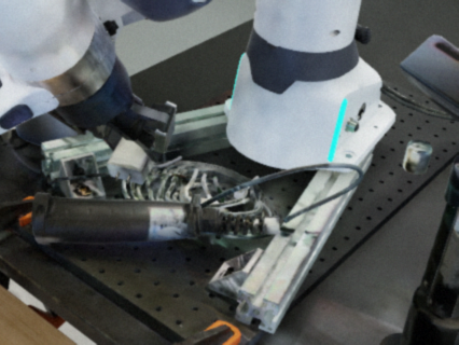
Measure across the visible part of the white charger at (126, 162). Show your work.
Physical size ≈ 4.3 cm
Edge pixels: (112, 154), (147, 174)
Size in pixels = sqrt((147 - 112)^2 + (174 - 154)^2) = 40 px
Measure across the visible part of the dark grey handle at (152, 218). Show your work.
Physical size ≈ 24.8 cm
Edge pixels: (31, 218), (279, 218)
Size in pixels = 279 - 31 = 248 px
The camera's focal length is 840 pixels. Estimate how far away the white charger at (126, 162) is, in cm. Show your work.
Distance from the camera = focal length * physical size / size in pixels = 840 * 4.3 / 40 = 90.3 cm
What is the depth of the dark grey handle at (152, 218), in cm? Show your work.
Distance from the camera = focal length * physical size / size in pixels = 840 * 24.8 / 248 = 84.0 cm
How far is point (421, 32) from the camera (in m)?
1.406
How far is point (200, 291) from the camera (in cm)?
82.5
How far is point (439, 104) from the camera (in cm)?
64.6
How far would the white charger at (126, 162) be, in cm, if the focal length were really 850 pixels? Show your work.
Distance from the camera = focal length * physical size / size in pixels = 850 * 4.3 / 40 = 91.4 cm
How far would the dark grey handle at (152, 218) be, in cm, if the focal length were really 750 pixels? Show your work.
Distance from the camera = focal length * physical size / size in pixels = 750 * 24.8 / 248 = 75.0 cm
